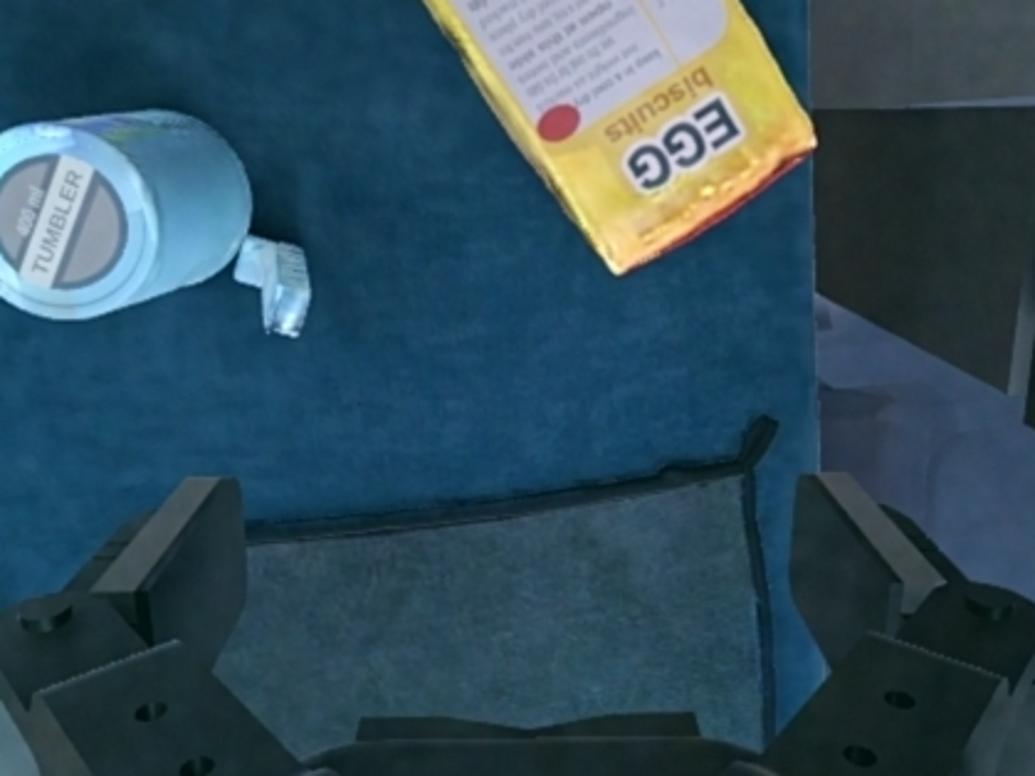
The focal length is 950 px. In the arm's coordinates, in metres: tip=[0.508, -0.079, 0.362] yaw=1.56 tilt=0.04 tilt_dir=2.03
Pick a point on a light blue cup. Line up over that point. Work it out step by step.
Light blue cup: pixel (60, 181)
Going straight down, the gripper lands at: (492, 255)
Error right in the image ≈ -0.145 m
Error up in the image ≈ 0.040 m
Image right, in the arm's axes = (cos(yaw), sin(yaw)) = (cos(1.56), sin(1.56)) = (0.011, 1.000)
Image up, in the arm's axes = (-sin(yaw), cos(yaw)) = (-1.000, 0.011)
Move = error right × image right + error up × image up = -0.145 × (0.011, 1.000) + 0.040 × (-1.000, 0.011) = (-0.042, -0.145) m
Goal = tip + move = (0.508, -0.079) + (-0.042, -0.145) = (0.466, -0.224) m
Distance to move = √((-0.042)² + (-0.145)²) = 0.151 m
Lined up already (within 0.02 m)? 0.151 ≥ 0.02, so no
